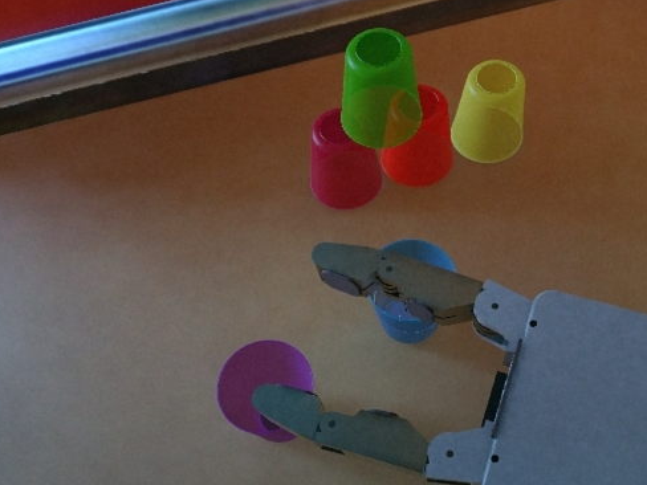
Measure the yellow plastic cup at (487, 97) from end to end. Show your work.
Actual size: about 10.3 cm
Edges: (486, 162), (489, 61)
Apparent size = sqrt((489 - 486)^2 + (162 - 61)^2) = 101 px
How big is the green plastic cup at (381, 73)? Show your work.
Actual size: about 10.3 cm
Edges: (381, 28), (381, 148)
Apparent size = 148 - 28 = 120 px
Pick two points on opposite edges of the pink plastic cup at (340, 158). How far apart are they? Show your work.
Actual size: about 6.7 cm
Edges: (311, 158), (377, 158)
Apparent size = 377 - 311 = 66 px
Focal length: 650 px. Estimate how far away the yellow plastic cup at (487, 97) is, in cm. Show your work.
Distance = focal length * actual size / apparent size = 650 * 10.3 / 101 = 66.3 cm
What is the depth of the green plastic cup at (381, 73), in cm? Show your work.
Distance = focal length * actual size / apparent size = 650 * 10.3 / 120 = 55.8 cm
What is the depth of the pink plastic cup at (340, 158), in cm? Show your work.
Distance = focal length * actual size / apparent size = 650 * 6.7 / 66 = 66.0 cm
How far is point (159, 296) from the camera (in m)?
0.65
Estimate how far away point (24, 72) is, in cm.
72.5
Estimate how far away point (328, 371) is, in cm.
60.8
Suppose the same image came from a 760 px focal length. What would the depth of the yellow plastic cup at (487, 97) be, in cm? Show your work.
Distance = focal length * actual size / apparent size = 760 * 10.3 / 101 = 77.5 cm
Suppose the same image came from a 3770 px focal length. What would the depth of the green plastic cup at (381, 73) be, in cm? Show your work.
Distance = focal length * actual size / apparent size = 3770 * 10.3 / 120 = 323.6 cm
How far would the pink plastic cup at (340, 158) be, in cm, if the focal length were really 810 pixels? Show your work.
Distance = focal length * actual size / apparent size = 810 * 6.7 / 66 = 82.2 cm
